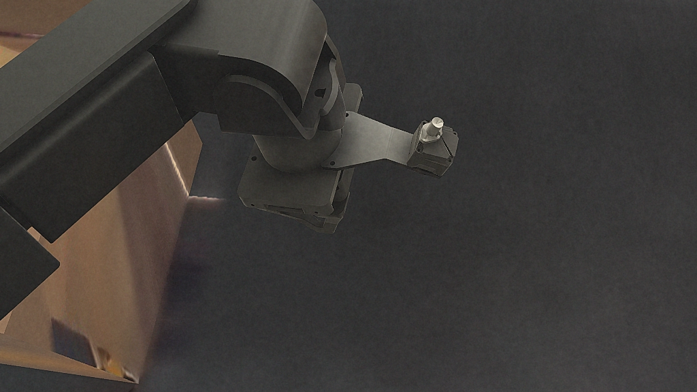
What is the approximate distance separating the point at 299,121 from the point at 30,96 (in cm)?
14.2

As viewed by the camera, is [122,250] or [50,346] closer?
[50,346]

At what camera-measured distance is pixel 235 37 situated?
1.078 feet

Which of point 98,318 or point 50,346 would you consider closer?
point 50,346

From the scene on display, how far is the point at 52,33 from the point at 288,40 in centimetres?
12.1

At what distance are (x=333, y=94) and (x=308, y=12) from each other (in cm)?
5.2

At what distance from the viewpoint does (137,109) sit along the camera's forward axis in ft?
1.090

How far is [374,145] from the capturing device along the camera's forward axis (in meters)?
0.408

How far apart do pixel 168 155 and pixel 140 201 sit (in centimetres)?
16.1

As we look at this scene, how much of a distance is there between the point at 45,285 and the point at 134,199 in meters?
0.314

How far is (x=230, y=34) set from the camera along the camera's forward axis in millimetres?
330

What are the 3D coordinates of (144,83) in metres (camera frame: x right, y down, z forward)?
(-0.107, -0.059, 0.326)

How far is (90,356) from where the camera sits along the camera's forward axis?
1060 millimetres

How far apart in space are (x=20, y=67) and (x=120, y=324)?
953 mm

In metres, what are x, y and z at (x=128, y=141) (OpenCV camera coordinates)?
(-0.120, -0.030, 0.341)

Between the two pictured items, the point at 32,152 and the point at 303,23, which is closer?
the point at 32,152

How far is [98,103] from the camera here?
0.309 metres

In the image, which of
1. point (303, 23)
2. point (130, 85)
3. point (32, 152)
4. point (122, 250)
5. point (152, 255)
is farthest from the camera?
point (152, 255)

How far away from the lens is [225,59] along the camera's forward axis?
32.6cm

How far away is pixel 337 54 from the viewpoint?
1.291ft

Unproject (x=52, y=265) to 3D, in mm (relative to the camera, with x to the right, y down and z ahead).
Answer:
(-152, 35, 319)

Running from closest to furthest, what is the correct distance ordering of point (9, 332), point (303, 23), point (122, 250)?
point (303, 23)
point (9, 332)
point (122, 250)

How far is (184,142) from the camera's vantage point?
4.674 feet
